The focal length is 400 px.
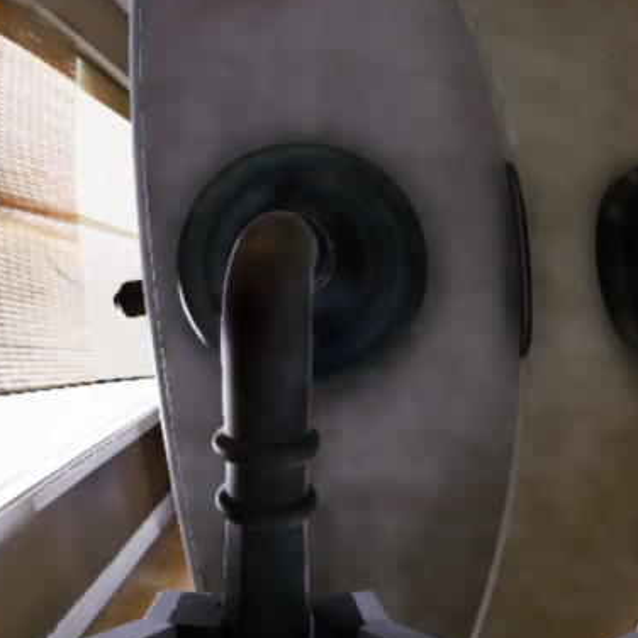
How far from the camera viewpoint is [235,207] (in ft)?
0.333

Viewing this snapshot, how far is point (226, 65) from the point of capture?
107mm

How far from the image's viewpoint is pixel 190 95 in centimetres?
10.8

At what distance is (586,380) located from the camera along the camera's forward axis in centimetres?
10.7

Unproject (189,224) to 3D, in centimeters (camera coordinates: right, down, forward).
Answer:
(-3.4, -2.7, 10.2)

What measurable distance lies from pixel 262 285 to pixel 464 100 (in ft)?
0.320

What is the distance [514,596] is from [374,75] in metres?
0.181

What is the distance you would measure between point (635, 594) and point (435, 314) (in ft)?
0.540

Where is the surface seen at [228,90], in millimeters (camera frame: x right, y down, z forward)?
(-24, -72, 108)

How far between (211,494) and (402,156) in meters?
0.119

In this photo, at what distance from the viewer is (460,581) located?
0.369 ft

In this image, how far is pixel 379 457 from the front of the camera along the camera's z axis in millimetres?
112

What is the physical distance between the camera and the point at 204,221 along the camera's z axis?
0.338 ft

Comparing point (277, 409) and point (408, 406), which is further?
point (408, 406)

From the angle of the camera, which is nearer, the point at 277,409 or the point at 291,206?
the point at 277,409

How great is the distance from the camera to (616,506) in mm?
109

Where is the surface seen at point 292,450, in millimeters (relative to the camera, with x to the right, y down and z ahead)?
(-3, 18, 51)

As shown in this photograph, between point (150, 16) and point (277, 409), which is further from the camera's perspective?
point (150, 16)

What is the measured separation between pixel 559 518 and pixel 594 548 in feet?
0.094

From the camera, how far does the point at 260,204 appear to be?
0.335ft

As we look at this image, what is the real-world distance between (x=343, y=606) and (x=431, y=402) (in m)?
0.063
